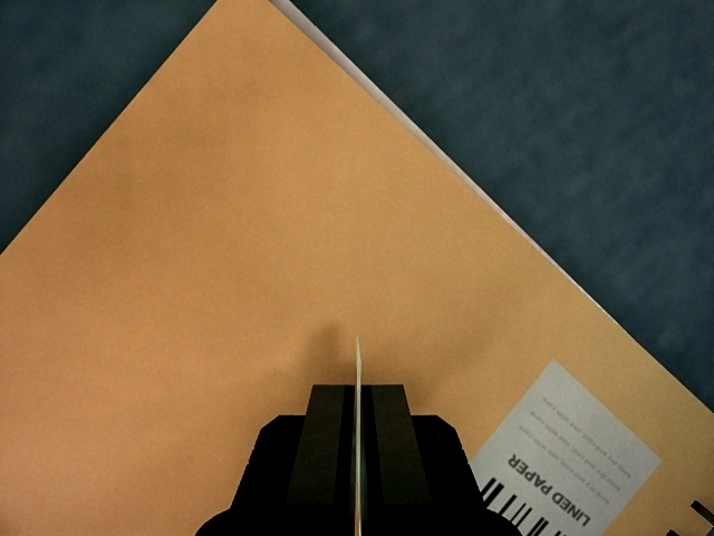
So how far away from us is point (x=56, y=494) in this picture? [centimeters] 10.5 centimeters
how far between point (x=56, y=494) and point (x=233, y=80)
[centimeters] 7.5 centimeters
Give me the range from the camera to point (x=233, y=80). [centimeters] 10.0 centimeters
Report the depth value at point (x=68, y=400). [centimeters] 10.3 centimeters
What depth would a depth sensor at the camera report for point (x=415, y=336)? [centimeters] 11.5 centimeters
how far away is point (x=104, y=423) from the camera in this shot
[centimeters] 10.5 centimeters
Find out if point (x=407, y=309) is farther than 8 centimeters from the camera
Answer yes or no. yes
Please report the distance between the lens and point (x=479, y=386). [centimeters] 12.0 centimeters
